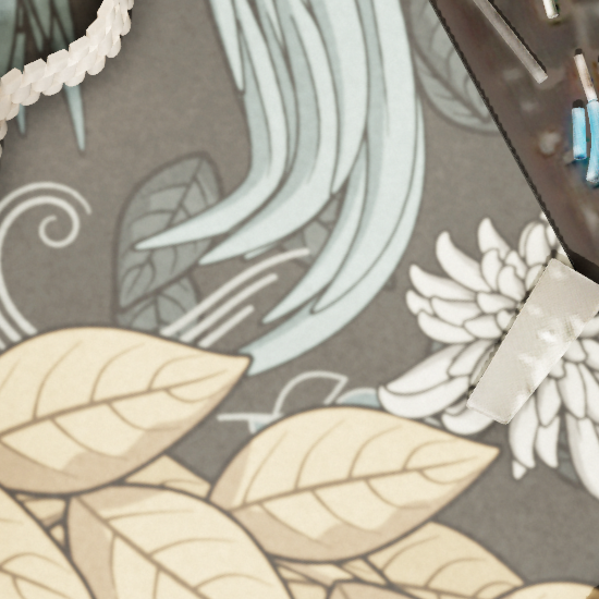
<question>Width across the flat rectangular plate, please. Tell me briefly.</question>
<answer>I'd put it at 0.4 inches.</answer>
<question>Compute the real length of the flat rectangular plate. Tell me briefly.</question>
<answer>Around 1.2 inches, longest side.</answer>
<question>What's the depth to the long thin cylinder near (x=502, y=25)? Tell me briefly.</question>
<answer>26.4 inches or so.</answer>
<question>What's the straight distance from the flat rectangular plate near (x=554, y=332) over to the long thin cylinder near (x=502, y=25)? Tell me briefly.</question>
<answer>Best guess: 2.4 inches.</answer>
